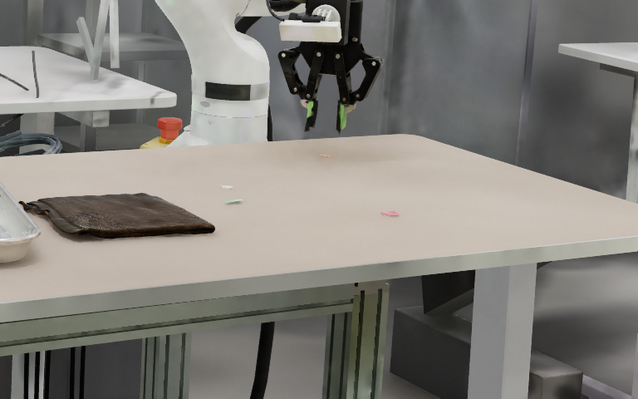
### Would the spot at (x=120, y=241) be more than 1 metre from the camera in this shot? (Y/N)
Y

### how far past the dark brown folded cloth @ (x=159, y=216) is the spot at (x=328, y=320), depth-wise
0.60 metres

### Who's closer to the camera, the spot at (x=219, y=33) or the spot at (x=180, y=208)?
The spot at (x=180, y=208)

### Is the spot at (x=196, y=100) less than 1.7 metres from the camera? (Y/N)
N

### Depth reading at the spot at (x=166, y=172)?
2.23 metres

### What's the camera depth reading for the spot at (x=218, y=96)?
2.57 metres

